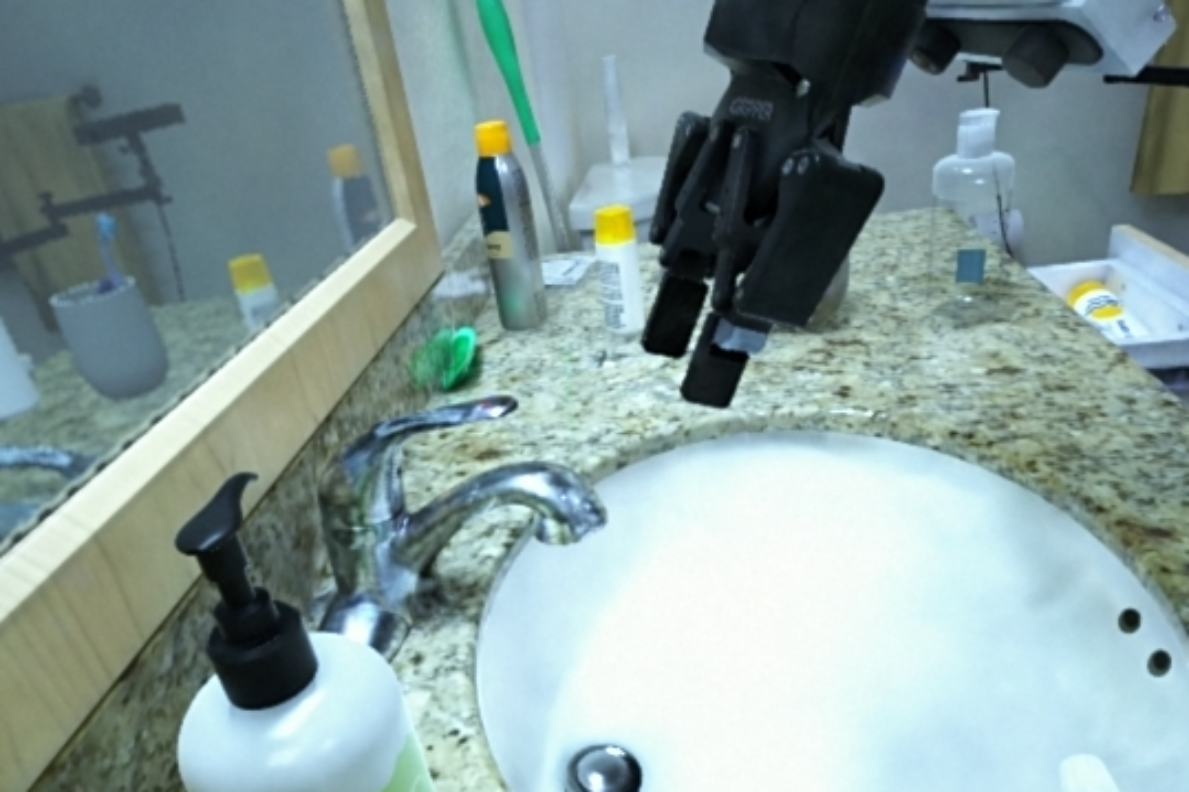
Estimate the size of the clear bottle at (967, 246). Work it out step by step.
Physical span ≈ 12.7 cm
Edges: (962, 321), (974, 159)
Apparent span = √((974 − 962)² + (321 − 159)²) = 162 px
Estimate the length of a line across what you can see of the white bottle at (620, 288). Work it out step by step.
Physical span ≈ 8.4 cm
Edges: (616, 245), (625, 335)
Apparent span = √((625 − 616)² + (335 − 245)²) = 90 px
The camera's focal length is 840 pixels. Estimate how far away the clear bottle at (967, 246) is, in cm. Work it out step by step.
Distance from the camera = focal length × physical span ÷ apparent span = 840 × 12.7 ÷ 162 = 65.9 cm
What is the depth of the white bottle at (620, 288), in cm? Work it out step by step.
Distance from the camera = focal length × physical span ÷ apparent span = 840 × 8.4 ÷ 90 = 78.4 cm
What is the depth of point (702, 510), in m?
0.665
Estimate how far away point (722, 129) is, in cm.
33.1
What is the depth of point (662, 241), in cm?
38.9
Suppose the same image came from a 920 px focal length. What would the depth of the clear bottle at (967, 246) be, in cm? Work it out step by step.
Distance from the camera = focal length × physical span ÷ apparent span = 920 × 12.7 ÷ 162 = 72.1 cm
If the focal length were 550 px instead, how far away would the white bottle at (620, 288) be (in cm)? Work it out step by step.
Distance from the camera = focal length × physical span ÷ apparent span = 550 × 8.4 ÷ 90 = 51.3 cm
